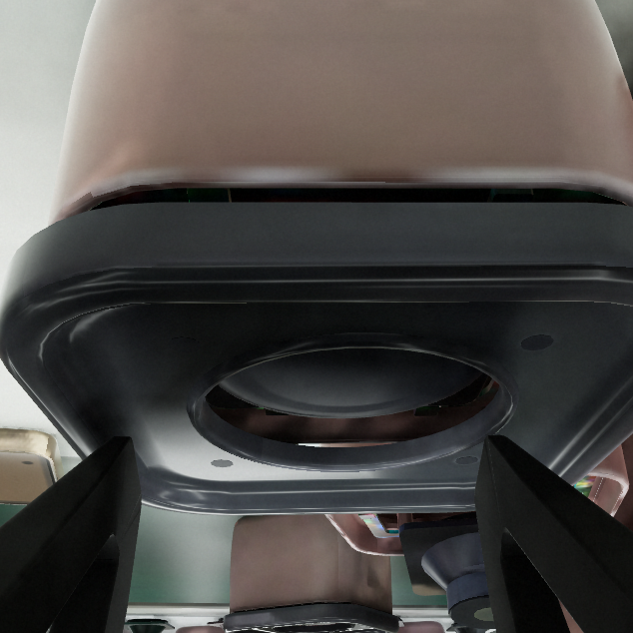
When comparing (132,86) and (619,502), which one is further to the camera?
(619,502)

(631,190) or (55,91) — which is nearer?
(631,190)

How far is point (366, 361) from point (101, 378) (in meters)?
0.040

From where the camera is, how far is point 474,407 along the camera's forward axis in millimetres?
149

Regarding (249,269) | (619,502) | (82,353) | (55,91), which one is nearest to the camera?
(249,269)

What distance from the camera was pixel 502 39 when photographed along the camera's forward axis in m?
0.089

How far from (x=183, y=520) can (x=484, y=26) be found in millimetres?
402

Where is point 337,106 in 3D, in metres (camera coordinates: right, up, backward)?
(0.003, 0.025, -0.083)

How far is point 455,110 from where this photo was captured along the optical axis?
0.083m

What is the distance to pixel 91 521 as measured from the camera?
3.38 inches

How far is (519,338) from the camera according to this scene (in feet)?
0.289

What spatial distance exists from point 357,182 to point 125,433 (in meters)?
0.059

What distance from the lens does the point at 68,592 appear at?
0.079 meters

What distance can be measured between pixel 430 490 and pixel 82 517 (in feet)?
0.253

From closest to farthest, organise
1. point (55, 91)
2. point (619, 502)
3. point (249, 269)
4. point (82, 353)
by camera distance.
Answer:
point (249, 269)
point (82, 353)
point (55, 91)
point (619, 502)

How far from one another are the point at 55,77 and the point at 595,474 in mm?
150

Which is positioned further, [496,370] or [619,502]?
[619,502]

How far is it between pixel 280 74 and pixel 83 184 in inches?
1.06

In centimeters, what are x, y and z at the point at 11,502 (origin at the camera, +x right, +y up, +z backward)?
(-15.1, -9.2, -34.4)

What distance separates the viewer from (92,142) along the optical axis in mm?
84

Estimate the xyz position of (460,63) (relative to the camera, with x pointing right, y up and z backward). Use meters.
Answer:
(0.018, 0.031, -0.087)

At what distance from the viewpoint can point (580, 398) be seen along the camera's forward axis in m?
0.104

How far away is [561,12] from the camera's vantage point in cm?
9.4
